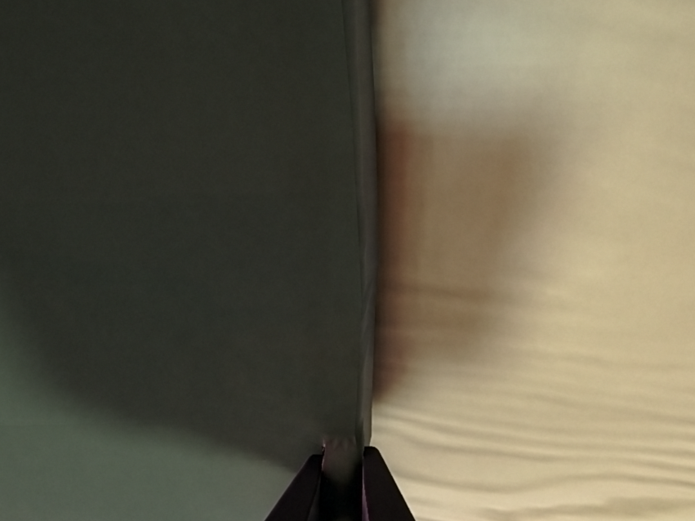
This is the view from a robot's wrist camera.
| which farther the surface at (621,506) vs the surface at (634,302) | the surface at (621,506) |
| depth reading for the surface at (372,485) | 8.2 centimeters |
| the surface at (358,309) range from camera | 8.7 centimeters |
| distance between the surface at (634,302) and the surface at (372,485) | 6.9 centimeters |
